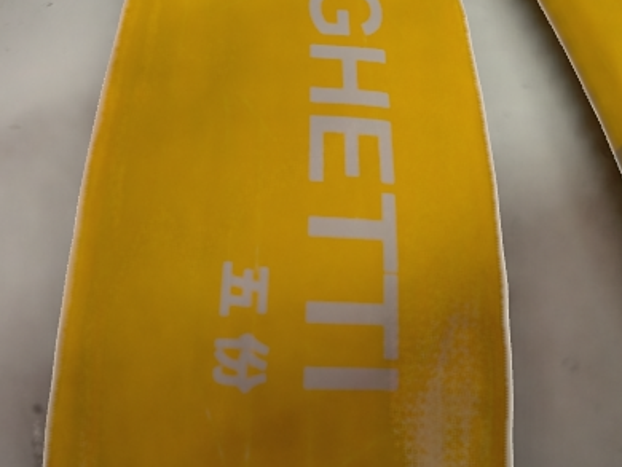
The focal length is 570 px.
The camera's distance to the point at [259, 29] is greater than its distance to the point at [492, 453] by 21mm.
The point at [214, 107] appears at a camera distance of 99mm.
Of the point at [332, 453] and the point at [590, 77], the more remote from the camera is the point at [590, 77].
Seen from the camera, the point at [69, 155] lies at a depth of 146mm.
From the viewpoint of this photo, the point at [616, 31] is 126mm away.
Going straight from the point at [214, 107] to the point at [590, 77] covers 95mm.
